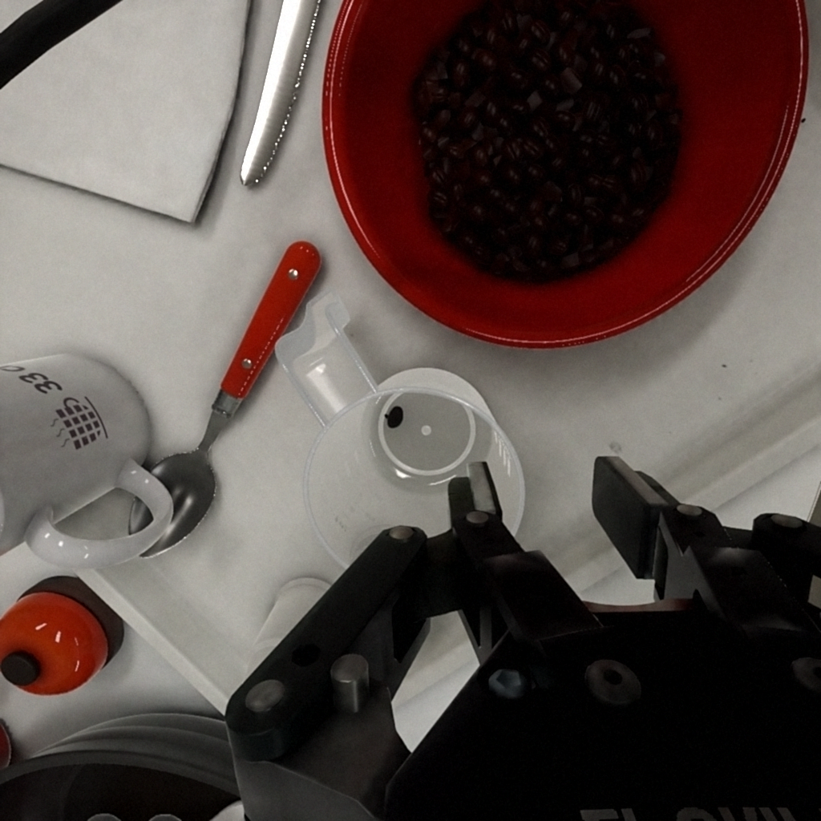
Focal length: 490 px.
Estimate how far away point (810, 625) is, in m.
0.073
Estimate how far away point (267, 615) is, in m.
0.302
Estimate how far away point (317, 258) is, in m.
0.236
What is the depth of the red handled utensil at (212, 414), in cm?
26.6
